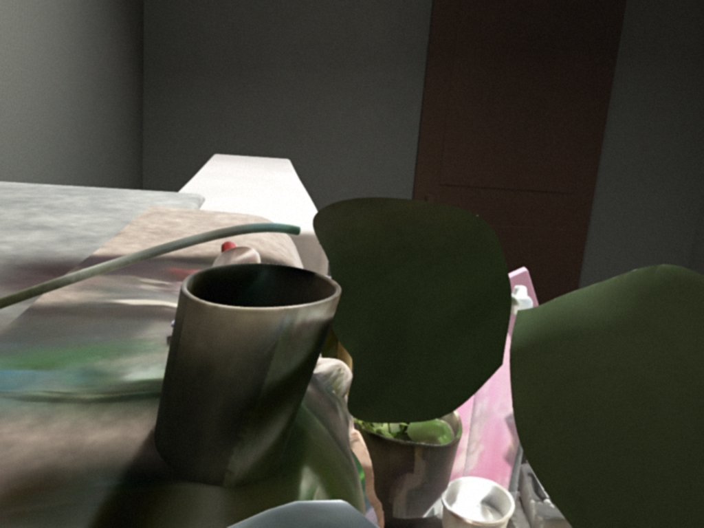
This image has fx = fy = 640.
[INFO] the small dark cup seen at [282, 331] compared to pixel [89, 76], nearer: The small dark cup seen at [282, 331].
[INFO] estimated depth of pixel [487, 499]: 639 mm.
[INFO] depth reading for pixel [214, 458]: 189 mm.
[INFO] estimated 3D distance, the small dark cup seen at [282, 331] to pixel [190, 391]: 34 mm.
